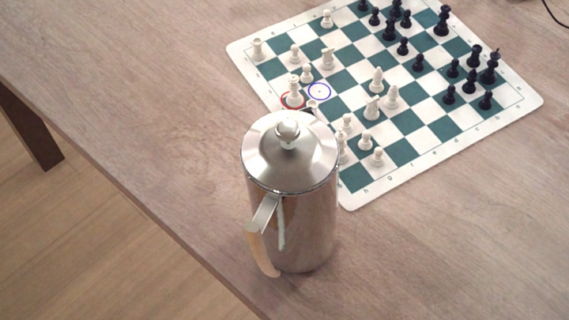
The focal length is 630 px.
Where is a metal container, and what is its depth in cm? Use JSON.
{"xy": [276, 241], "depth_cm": 72.1}
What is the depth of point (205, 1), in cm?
106.1
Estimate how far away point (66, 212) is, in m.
1.664
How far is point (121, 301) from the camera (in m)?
1.525
